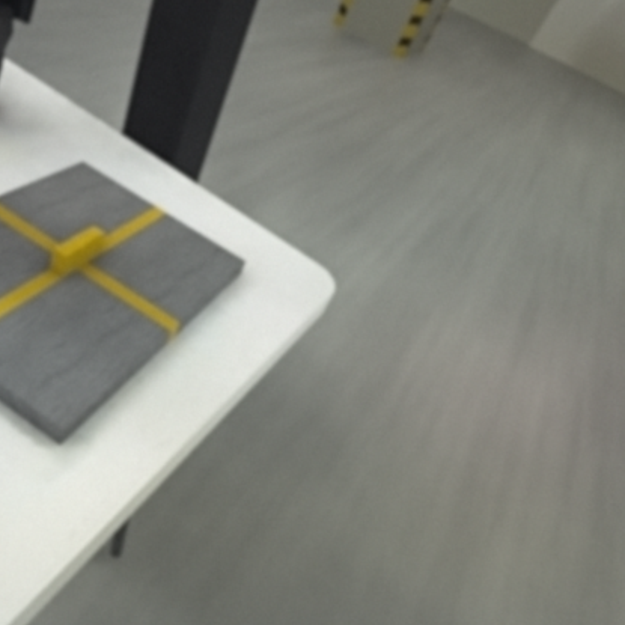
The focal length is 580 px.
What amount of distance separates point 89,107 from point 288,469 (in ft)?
5.818

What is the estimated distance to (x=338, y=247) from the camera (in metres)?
2.302

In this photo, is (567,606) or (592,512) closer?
(567,606)

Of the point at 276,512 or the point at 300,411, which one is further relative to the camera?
the point at 300,411

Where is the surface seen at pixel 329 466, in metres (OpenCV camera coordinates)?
(0.036, 0.381, 1.496)

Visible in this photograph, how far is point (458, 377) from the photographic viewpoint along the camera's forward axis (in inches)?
78.63

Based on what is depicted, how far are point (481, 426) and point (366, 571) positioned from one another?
27.21 inches

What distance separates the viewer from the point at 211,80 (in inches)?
45.65

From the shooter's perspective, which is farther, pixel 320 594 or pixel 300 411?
pixel 300 411

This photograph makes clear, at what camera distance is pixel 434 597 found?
136.0 cm

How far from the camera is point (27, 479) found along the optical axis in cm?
38.9

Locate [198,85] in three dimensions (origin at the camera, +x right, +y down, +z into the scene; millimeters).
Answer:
(-230, -457, 1123)

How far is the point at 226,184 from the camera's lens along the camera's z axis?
231.9 centimetres

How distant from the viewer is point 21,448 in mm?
403

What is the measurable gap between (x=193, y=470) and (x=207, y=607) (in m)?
0.287

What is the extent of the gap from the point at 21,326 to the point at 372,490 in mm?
1195

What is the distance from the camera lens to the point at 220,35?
1.087 m

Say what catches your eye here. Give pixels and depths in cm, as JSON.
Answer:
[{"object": "lid", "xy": [101, 270], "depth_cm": 53.6}]
